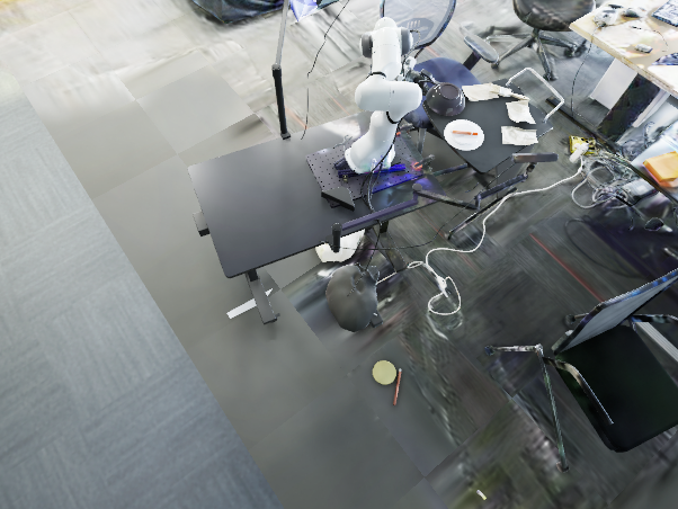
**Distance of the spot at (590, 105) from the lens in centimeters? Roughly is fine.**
Roughly 334 cm

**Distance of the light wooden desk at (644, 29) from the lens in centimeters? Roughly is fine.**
Roughly 260 cm

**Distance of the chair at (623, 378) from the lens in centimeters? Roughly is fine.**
Roughly 197 cm

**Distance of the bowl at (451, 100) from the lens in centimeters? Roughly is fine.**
Roughly 227 cm

